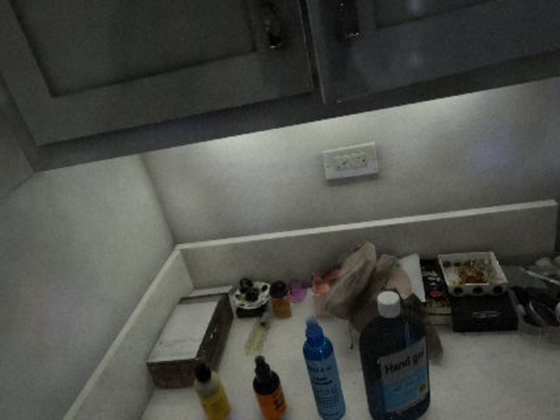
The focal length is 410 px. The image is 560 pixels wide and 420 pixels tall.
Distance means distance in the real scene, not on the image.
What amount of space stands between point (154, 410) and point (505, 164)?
0.835 m

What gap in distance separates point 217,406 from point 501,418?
1.473 feet

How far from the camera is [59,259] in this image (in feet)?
2.069

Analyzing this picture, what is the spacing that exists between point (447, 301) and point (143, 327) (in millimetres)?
596

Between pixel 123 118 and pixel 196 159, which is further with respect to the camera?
pixel 196 159

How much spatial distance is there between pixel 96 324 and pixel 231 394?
278mm

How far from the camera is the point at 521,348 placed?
0.721 meters

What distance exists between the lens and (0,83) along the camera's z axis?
54.4 cm

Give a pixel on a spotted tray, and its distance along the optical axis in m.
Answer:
(496, 290), 0.791 m

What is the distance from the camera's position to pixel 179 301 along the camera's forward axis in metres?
0.955

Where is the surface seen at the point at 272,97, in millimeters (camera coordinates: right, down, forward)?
(-10, -136, 491)

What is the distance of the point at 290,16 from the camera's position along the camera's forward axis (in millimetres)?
448

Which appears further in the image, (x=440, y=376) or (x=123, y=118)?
(x=440, y=376)

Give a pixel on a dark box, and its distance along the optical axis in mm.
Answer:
(176, 372), 776 mm

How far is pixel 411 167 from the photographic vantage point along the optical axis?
846 mm

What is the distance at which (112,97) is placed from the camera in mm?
515

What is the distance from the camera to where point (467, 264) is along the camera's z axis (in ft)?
2.864

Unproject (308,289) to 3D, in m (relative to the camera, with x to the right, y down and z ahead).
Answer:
(0.070, 0.194, 0.994)

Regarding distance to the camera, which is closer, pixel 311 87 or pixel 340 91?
pixel 340 91
